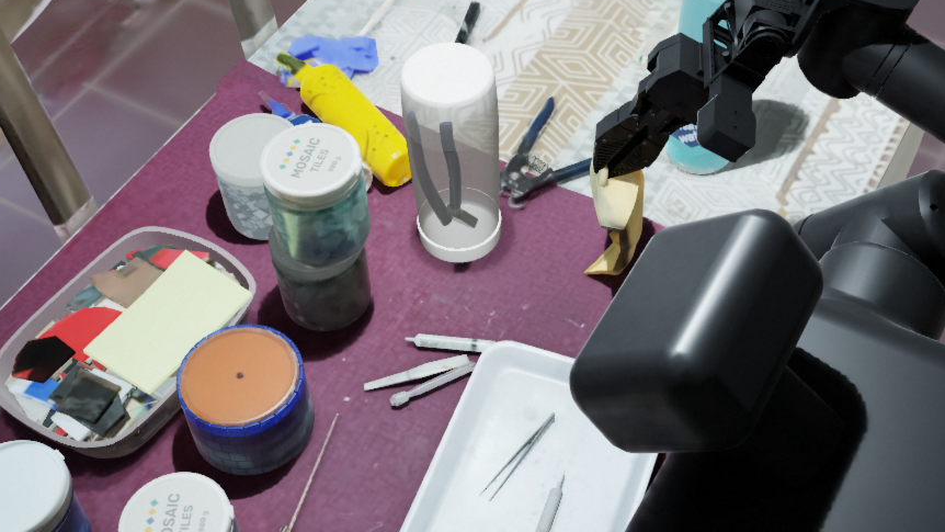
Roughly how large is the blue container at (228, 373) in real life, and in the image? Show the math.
Physical size ≈ 15.3 cm
Opposite edges: (227, 326), (263, 472)
Size in the image = √((263 - 227)² + (472 - 326)²) = 150 px
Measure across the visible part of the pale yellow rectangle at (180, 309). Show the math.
Physical size ≈ 15.6 cm
Opposite edges: (116, 373), (220, 272)
Size in the image = √((220 - 116)² + (373 - 272)²) = 145 px
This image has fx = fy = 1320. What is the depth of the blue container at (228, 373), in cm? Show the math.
Depth = focal length · physical size / size in the image = 1320 · 15.3 / 150 = 134.6 cm
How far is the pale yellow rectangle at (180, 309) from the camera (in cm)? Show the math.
Depth = focal length · physical size / size in the image = 1320 · 15.6 / 145 = 142.0 cm
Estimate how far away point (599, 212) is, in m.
1.40
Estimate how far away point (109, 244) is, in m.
1.55
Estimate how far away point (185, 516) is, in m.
1.19
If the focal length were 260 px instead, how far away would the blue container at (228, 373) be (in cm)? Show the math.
Depth = focal length · physical size / size in the image = 260 · 15.3 / 150 = 26.5 cm
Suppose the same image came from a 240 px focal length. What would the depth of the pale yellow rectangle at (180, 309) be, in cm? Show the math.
Depth = focal length · physical size / size in the image = 240 · 15.6 / 145 = 25.8 cm
